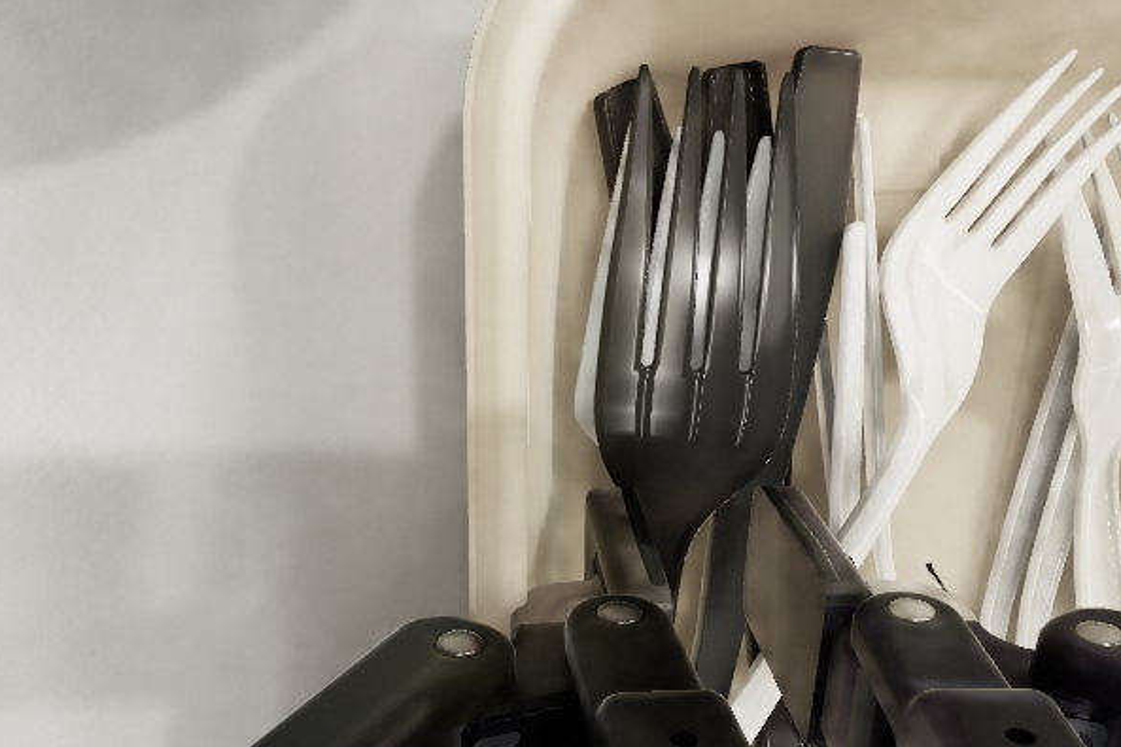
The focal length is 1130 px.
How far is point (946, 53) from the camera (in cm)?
16.3
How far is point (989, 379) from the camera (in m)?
0.200
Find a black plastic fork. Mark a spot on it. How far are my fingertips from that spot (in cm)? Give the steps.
Where the fingertips would meet: at (687, 545), depth ≈ 17.2 cm
Black plastic fork: at (660, 411), depth ≈ 15.8 cm
Forward = object depth - fingertip depth = 15.8 - 17.2 = -1.4 cm
Right of the fingertips ≈ -0.6 cm
Down from the fingertips ≈ -1.9 cm
Distance = sqrt(forward^2 + right^2 + down^2) = sqrt((-1.4)^2 + (-0.6)^2 + (-1.9)^2) = 2.4 cm
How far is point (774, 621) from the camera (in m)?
0.158
